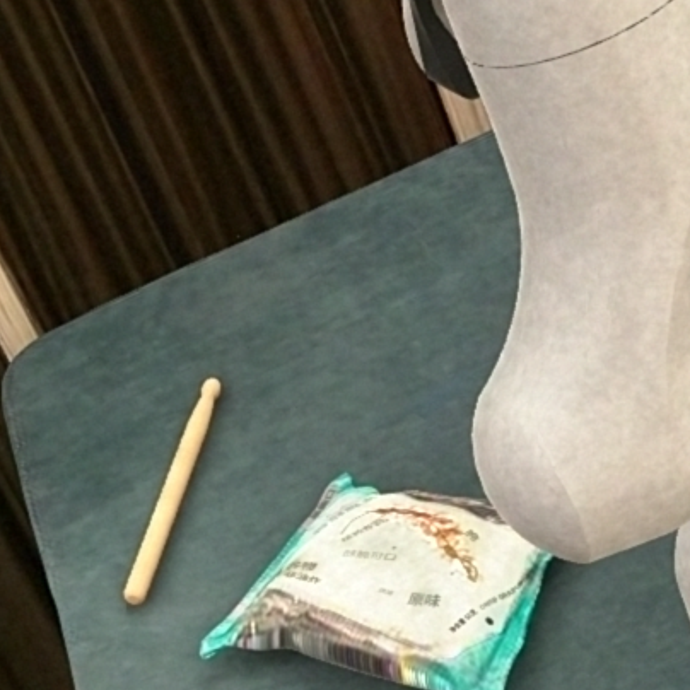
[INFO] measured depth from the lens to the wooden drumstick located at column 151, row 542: 1.70 meters
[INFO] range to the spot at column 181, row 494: 1.75 meters
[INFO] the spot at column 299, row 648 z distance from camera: 1.55 meters
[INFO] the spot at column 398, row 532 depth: 1.57 meters
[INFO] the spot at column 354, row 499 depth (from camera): 1.62 meters
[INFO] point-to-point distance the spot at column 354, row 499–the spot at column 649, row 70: 0.68 meters
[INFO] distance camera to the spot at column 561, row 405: 1.05 meters
